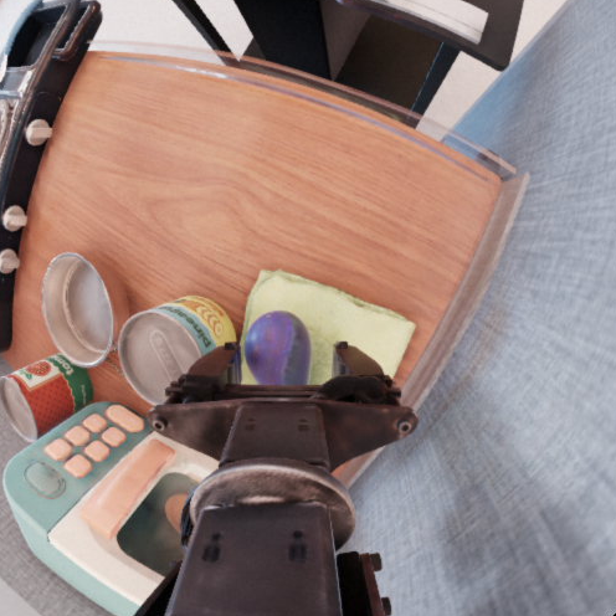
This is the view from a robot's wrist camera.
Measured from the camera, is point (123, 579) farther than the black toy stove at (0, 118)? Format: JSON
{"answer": false}
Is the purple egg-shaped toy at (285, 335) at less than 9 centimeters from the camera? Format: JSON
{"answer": false}
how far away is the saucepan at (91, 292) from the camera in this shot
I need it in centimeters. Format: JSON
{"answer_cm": 23.2}
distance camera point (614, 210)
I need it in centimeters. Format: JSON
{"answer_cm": 8.0}
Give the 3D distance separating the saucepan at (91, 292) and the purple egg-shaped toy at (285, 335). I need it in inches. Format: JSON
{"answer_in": 7.6}
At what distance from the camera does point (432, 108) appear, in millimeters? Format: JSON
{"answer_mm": 740}
